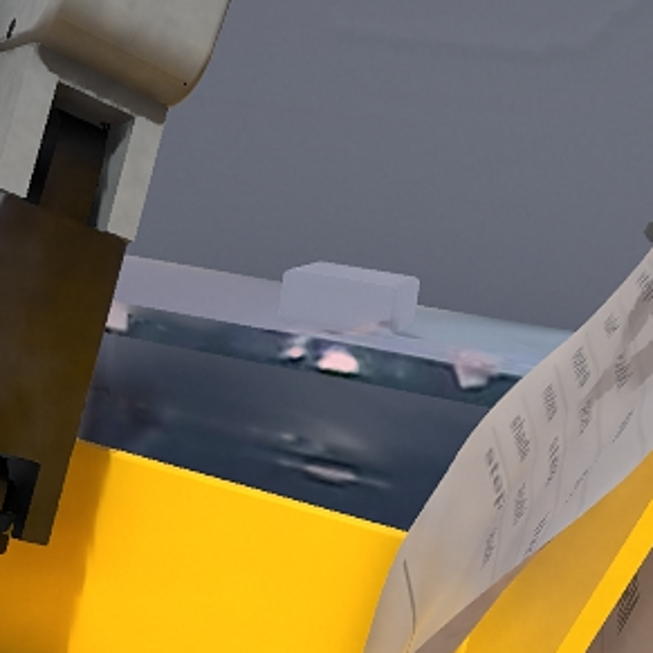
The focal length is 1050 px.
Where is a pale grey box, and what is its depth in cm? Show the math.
Location: (344, 304)
Edges: (282, 287), (415, 310)
Span in the image = sqrt((415 - 282)^2 + (310 - 287)^2) = 135 px
True span ≈ 19.7 cm
Depth = focal length * true span / span in the image = 1050 * 19.7 / 135 = 153.2 cm
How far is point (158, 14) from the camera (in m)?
0.242
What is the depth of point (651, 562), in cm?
16.8
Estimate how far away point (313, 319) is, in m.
1.425
